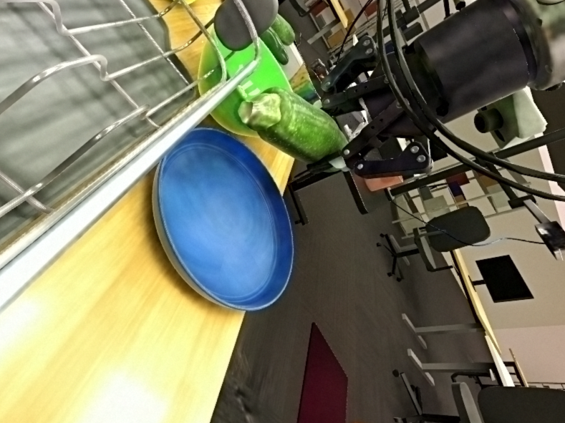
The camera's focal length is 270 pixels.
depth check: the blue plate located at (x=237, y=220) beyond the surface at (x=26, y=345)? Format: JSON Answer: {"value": true}
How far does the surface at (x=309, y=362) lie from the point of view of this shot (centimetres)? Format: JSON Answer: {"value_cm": 160.5}
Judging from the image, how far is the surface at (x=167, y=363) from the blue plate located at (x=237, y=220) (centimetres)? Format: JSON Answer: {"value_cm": 14.6}
